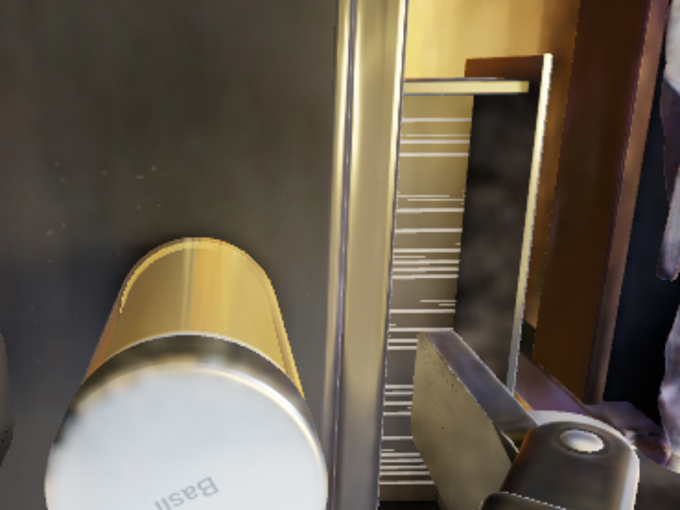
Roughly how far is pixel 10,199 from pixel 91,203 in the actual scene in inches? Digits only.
0.8
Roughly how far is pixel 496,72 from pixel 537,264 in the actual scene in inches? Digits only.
32.7
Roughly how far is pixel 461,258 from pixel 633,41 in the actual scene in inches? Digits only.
17.0
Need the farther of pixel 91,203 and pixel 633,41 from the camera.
pixel 633,41
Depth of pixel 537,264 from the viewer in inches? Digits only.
60.0
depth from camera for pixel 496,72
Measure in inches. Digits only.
29.7
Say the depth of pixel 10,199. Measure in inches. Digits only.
6.8
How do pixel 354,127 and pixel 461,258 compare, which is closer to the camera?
pixel 354,127
